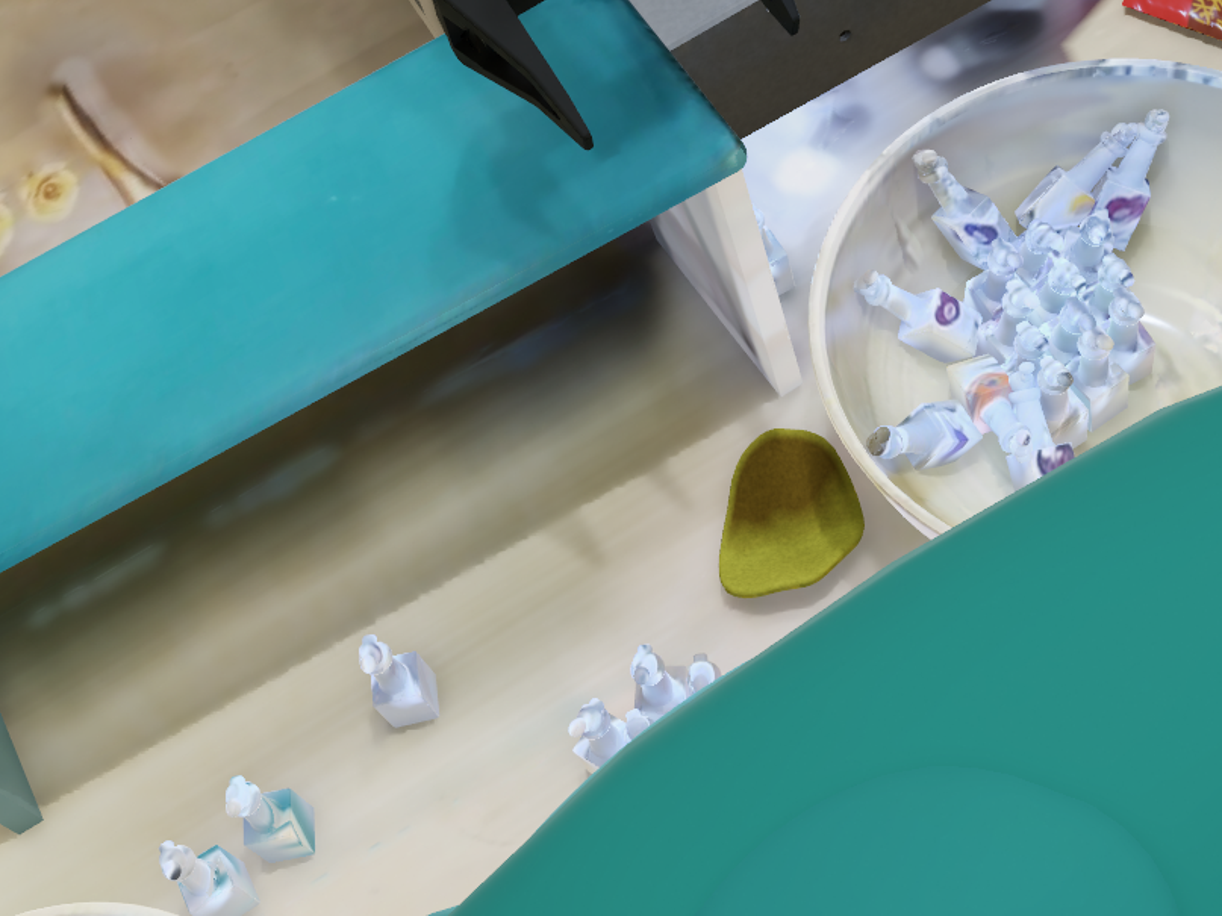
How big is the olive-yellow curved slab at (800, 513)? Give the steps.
Actual span ~ 7.0 cm
Edges: (726, 513), (862, 513)
Span in pixels = 862 - 726 = 136 px
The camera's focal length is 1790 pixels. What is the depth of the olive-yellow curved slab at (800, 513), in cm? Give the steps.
Depth = focal length * actual span / span in pixels = 1790 * 7.0 / 136 = 92.1 cm
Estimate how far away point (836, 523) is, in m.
0.902
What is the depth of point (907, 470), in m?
0.868
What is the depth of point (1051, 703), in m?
0.375
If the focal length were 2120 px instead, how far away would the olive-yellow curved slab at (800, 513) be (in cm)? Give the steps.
Depth = focal length * actual span / span in pixels = 2120 * 7.0 / 136 = 109.1 cm
